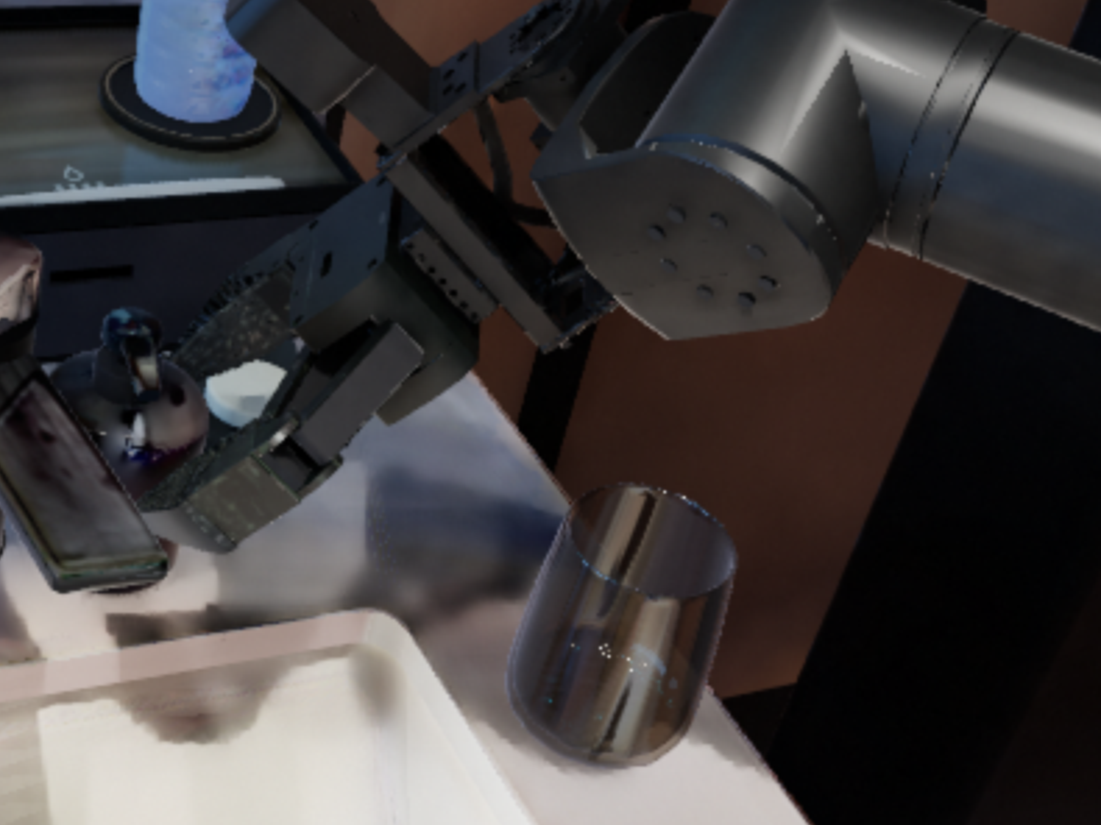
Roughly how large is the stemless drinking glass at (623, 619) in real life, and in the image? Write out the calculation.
Actual size ≈ 11.3 cm
Edges: (577, 760), (667, 490)
Apparent size = sqrt((667 - 577)^2 + (760 - 490)^2) = 285 px
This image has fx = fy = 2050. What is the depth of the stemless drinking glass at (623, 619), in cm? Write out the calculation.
Depth = focal length * actual size / apparent size = 2050 * 11.3 / 285 = 81.3 cm
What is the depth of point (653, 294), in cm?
66.4
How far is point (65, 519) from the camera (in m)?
0.673
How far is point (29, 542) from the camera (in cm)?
66.4
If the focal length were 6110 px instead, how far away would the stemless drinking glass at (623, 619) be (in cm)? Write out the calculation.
Depth = focal length * actual size / apparent size = 6110 * 11.3 / 285 = 242.3 cm
